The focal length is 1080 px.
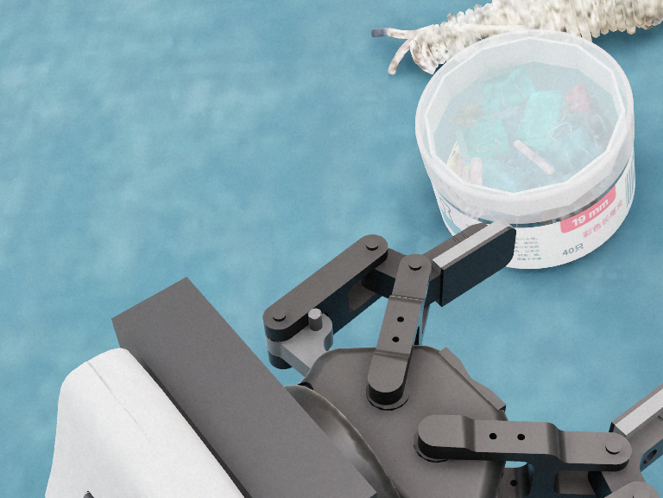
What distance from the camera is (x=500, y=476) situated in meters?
0.349

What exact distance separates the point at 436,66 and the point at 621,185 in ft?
0.482

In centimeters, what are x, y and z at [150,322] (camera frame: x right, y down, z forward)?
(-5.1, 2.1, 30.6)

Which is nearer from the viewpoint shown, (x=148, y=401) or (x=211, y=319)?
(x=148, y=401)

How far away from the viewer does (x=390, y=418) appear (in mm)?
360

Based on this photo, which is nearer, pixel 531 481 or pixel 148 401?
pixel 148 401

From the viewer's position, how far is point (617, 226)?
1.703 ft

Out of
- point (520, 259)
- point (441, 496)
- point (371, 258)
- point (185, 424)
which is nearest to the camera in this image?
point (185, 424)

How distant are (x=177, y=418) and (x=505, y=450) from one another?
118 mm

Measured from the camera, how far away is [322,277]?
1.316ft

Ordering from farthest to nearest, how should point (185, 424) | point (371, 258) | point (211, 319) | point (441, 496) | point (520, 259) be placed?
point (520, 259) → point (371, 258) → point (441, 496) → point (211, 319) → point (185, 424)

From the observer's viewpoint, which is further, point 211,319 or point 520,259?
point 520,259

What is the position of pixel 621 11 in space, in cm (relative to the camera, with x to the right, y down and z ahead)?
(15.1, -12.3, 55.7)

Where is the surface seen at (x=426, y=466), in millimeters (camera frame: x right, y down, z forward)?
(31, 70, 347)

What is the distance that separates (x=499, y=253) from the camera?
1.383ft

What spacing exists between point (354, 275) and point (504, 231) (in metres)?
0.062

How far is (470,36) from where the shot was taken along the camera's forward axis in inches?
22.98

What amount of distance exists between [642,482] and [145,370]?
161mm

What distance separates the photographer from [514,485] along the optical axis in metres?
0.371

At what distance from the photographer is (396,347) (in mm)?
372

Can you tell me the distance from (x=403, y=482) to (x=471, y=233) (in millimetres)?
115

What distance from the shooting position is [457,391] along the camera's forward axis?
36.6 cm
